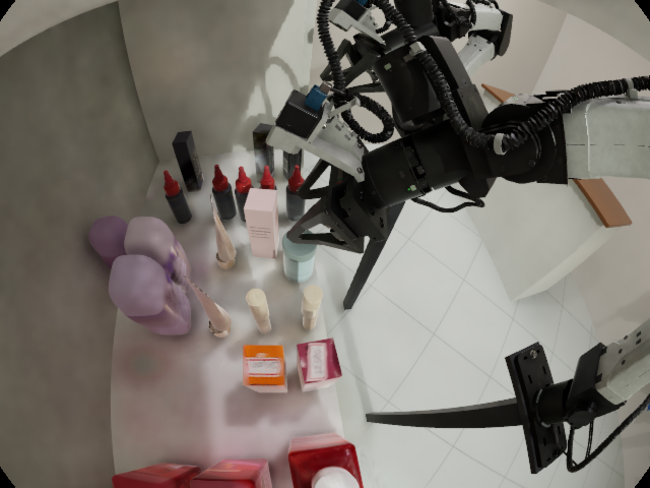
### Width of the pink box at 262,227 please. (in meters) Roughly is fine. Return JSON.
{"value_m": 0.04}

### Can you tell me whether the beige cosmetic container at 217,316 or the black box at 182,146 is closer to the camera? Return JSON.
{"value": "beige cosmetic container"}

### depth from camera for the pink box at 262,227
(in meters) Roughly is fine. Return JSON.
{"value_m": 0.32}

